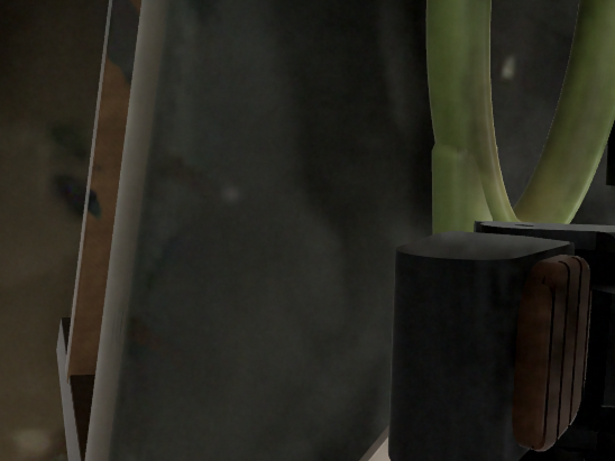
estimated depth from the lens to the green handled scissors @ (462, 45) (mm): 88
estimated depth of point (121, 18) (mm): 635
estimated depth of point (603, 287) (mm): 67
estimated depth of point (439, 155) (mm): 98
